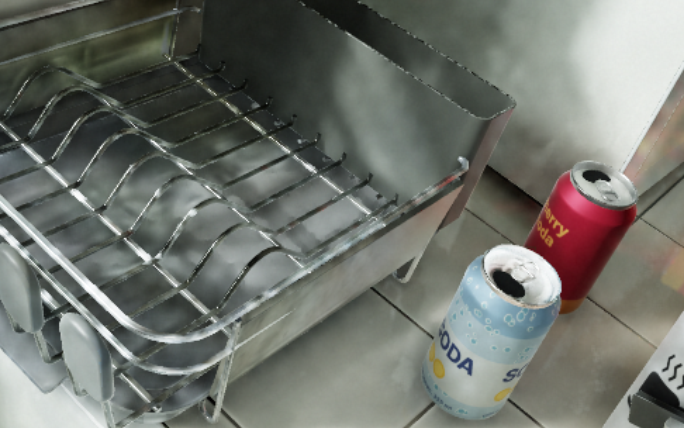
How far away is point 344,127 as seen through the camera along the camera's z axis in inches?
28.11

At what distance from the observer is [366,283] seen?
2.065 ft

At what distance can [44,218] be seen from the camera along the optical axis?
64.1cm

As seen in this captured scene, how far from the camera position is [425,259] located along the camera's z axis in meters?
0.740

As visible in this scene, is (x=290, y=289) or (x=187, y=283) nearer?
(x=290, y=289)

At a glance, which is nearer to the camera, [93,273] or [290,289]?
[290,289]

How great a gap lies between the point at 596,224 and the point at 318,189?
0.232 metres

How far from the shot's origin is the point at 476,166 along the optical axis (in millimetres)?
666

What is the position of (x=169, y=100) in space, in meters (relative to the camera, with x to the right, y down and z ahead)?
(-0.156, -0.102, 0.787)

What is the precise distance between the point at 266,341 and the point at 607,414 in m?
0.283

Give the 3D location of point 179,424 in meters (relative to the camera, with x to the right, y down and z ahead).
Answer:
(-0.105, 0.136, 0.562)

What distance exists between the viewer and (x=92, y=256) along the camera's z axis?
625 mm

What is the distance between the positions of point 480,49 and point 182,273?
346mm

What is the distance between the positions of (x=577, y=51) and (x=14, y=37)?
0.446 metres

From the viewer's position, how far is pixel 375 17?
0.713m

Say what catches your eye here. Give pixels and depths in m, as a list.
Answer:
- dish rack cutlery holder [345, 58]: 0.684 m
- grey metal dish rack [13, 71]: 0.664 m
- red soda can [589, 233]: 0.661 m

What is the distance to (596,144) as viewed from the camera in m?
0.743

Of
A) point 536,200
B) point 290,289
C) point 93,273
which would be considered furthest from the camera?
point 536,200
